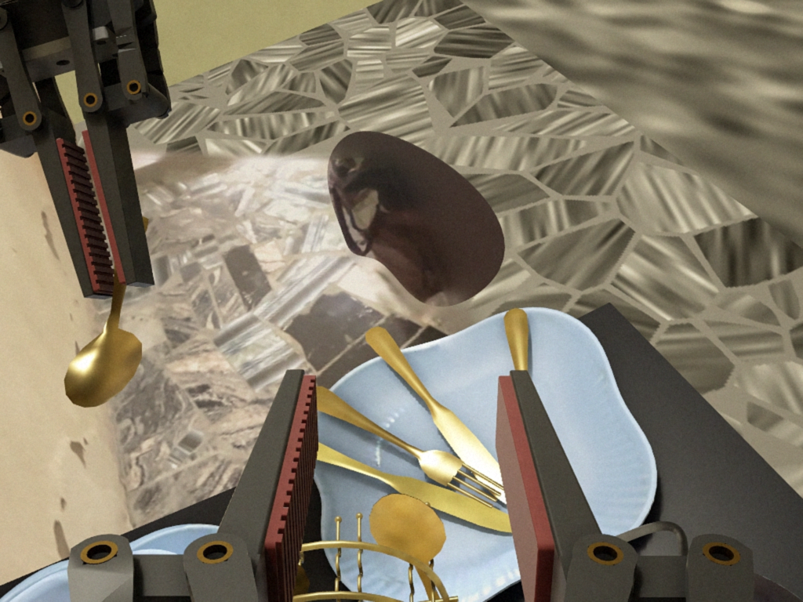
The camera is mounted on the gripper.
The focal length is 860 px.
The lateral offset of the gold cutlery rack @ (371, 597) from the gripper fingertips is 1.5 cm to the left.
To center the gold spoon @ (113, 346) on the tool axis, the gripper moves 12.0 cm to the left and 3.9 cm down.
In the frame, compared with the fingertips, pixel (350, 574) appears lower.
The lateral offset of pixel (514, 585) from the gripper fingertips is 7.7 cm to the right.
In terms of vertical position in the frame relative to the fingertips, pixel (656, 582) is further down.
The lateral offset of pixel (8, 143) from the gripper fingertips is 17.4 cm to the left.
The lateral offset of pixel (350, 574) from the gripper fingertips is 3.7 cm to the left.
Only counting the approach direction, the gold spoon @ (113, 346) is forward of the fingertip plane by 12.5 cm.
